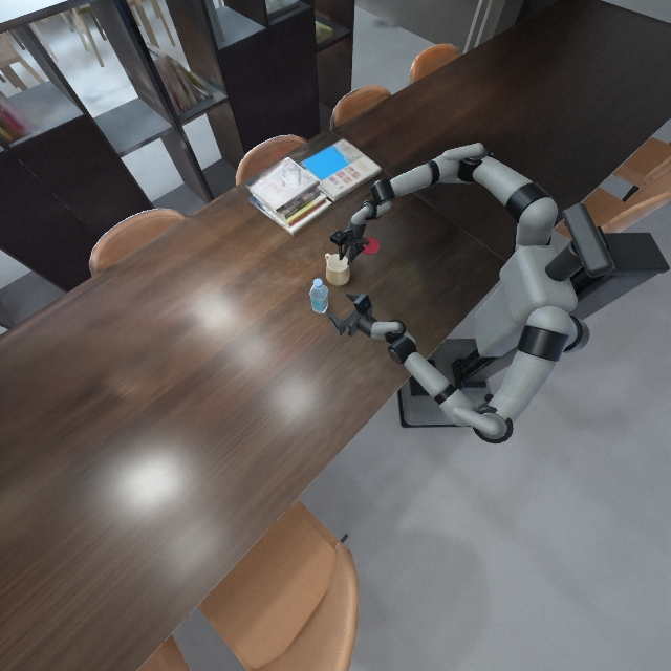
<question>Find the real distance, not the image one, between the cream mug located at (338, 269) and point (480, 190).
[1] 0.2 meters
[2] 0.3 meters
[3] 0.8 meters
[4] 0.5 meters</question>
<answer>3</answer>
<question>How far do you reckon the book located at (291, 177) is from point (458, 134)?
[1] 3.4 meters
[2] 0.9 meters
[3] 2.2 meters
[4] 1.4 meters</question>
<answer>2</answer>
<question>Is point (336, 639) farther from the camera than point (278, 564), or is it the other way around?
[1] point (336, 639)
[2] point (278, 564)</question>
<answer>2</answer>
